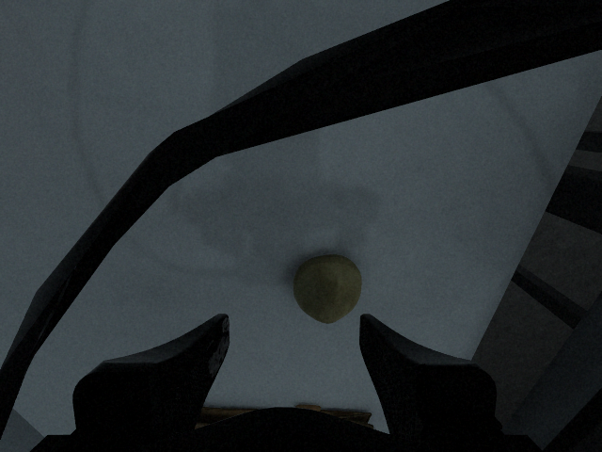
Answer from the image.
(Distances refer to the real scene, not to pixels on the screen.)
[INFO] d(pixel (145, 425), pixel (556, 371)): 348 mm
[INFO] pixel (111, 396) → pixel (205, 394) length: 51 mm
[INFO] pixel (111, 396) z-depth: 71 mm
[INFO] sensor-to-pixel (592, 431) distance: 196 mm
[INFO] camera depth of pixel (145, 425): 73 mm
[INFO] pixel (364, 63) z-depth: 24 mm
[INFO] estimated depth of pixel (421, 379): 75 mm
